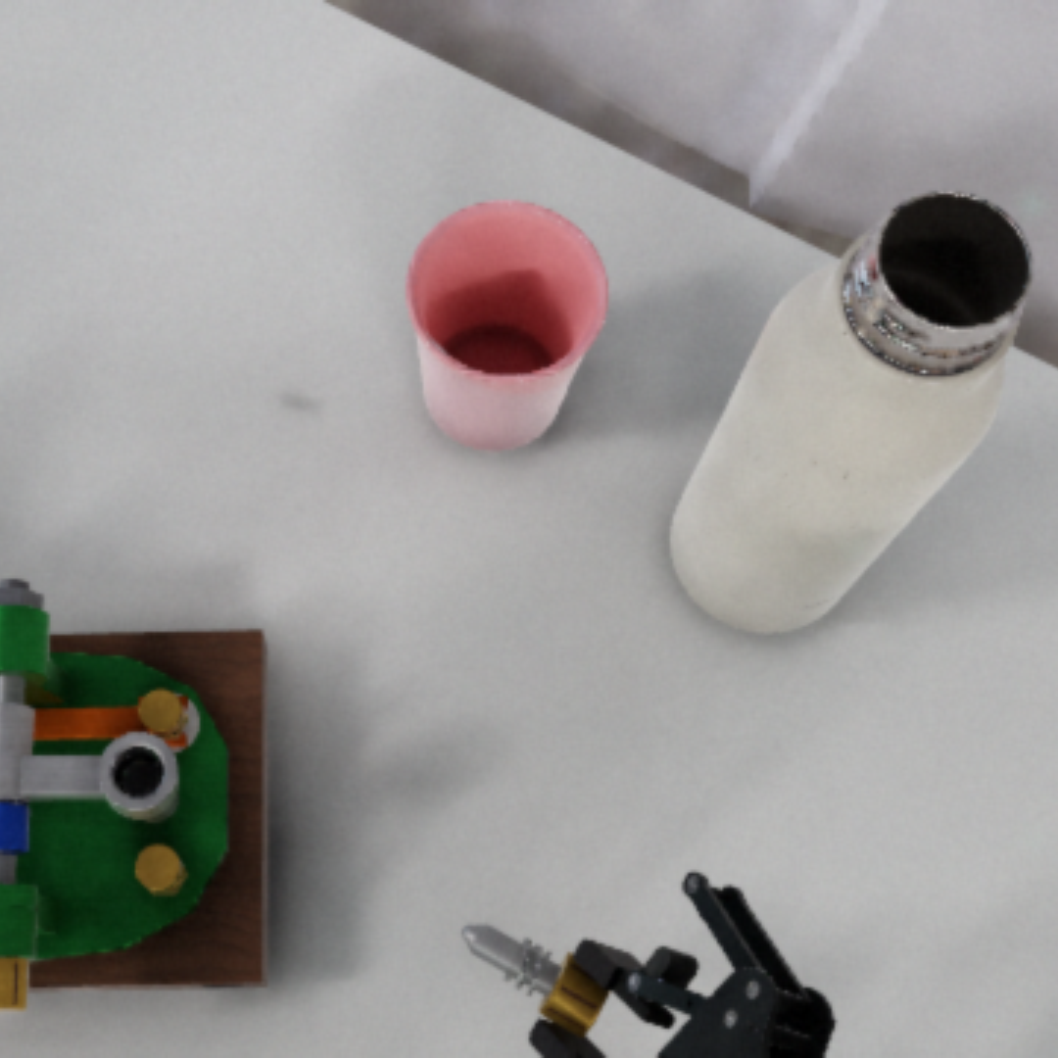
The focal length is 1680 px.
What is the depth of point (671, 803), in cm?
58.8
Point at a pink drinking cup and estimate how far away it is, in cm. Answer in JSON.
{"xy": [501, 348], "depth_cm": 64.2}
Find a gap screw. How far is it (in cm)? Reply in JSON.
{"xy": [580, 988], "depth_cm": 49.4}
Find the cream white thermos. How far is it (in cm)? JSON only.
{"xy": [759, 512], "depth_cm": 51.0}
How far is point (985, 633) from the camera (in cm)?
60.6
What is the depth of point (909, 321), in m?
0.403
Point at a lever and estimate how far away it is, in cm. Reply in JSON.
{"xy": [69, 777], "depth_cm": 51.6}
